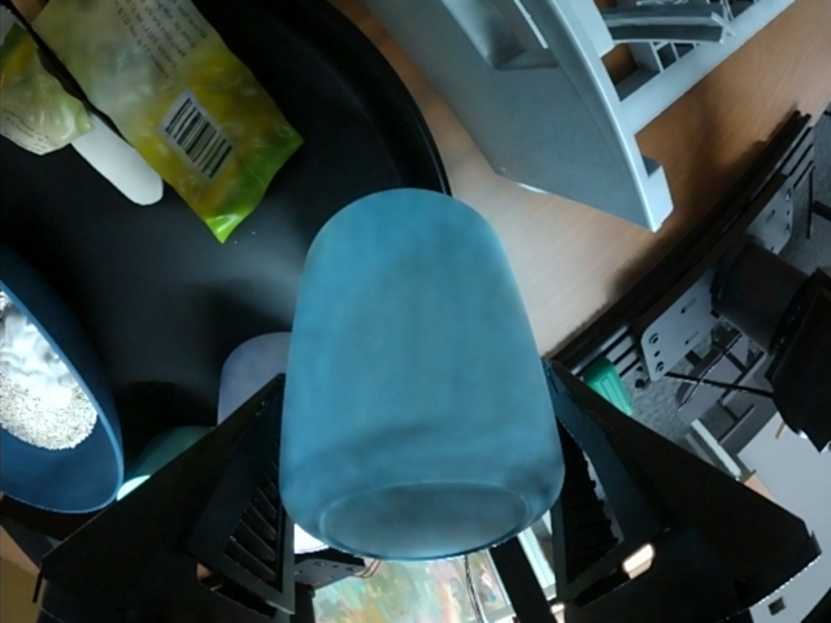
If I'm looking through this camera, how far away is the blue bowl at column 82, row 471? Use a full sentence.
Looking through the camera, the blue bowl at column 82, row 471 is about 16.3 cm away.
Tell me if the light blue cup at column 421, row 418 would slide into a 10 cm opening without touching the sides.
yes
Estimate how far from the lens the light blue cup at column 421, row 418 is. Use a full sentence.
Measured from the camera, the light blue cup at column 421, row 418 is 5.2 cm away.
